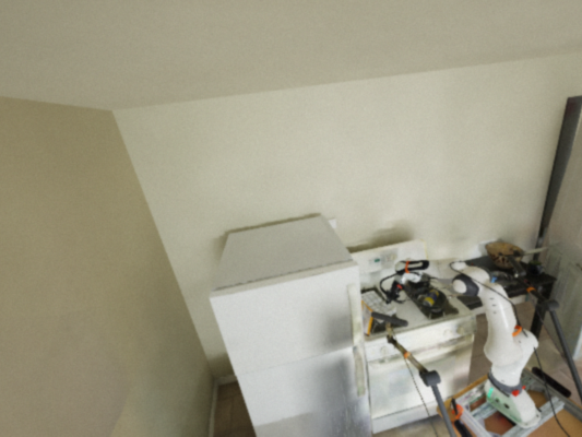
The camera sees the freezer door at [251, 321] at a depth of 1.24 m.
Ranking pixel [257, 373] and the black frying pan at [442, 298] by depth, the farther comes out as the black frying pan at [442, 298].
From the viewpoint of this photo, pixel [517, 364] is 1.12 m away.
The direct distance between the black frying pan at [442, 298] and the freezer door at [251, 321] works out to 1.31 m.
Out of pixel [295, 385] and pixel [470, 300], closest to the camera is pixel [295, 385].
